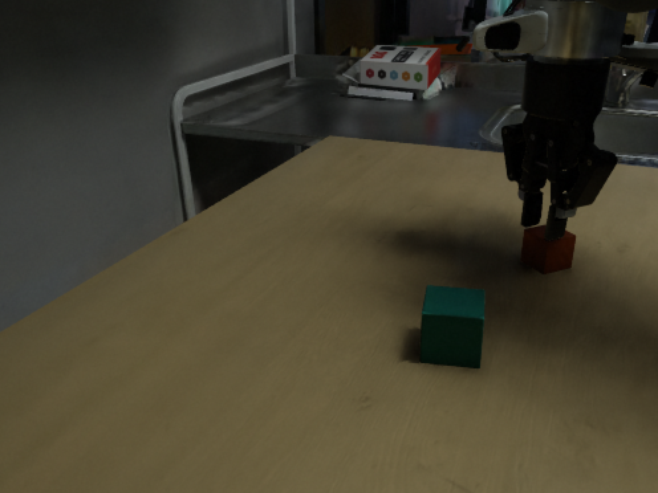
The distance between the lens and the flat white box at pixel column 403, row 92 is 1493 mm.
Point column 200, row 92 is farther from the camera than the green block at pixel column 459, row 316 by 950 mm.
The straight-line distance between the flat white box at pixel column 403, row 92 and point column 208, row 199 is 533 mm.
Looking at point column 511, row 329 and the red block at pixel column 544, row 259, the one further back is the red block at pixel column 544, row 259.
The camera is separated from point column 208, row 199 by 1542 mm.
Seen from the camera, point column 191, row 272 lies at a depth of 696 mm.
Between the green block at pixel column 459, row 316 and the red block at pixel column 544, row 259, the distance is 204 mm.
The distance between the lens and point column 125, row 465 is 431 mm.
